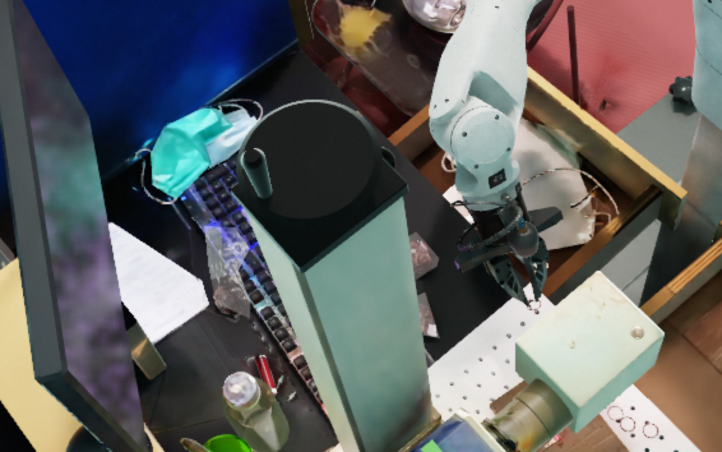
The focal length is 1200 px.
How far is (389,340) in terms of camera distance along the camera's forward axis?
103.8 centimetres

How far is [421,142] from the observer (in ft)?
6.310

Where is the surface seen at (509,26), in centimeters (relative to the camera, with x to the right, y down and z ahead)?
(18.8, -25.2, 151.2)

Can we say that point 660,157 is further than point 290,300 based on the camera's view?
Yes

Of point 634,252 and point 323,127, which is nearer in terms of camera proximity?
point 323,127

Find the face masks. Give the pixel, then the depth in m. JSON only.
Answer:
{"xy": [190, 157], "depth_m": 1.733}

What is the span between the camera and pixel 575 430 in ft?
4.158

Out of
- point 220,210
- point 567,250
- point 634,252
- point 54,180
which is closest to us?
point 54,180

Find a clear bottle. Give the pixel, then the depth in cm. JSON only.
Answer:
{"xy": [274, 429], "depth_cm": 150.0}

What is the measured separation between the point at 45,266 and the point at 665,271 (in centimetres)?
125.5

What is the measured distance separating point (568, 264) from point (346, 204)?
101.2cm

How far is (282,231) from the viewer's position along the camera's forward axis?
2.692 ft

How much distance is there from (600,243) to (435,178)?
305 mm

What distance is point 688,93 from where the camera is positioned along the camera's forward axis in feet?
8.228

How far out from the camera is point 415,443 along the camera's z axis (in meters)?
1.325

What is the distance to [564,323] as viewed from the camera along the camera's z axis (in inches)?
48.57

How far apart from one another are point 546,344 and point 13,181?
0.551 m

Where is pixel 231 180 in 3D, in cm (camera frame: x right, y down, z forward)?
(-18.7, -6.5, 173.1)

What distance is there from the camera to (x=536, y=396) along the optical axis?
1232mm

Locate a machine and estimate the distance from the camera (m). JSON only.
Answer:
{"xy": [350, 313], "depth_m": 0.934}
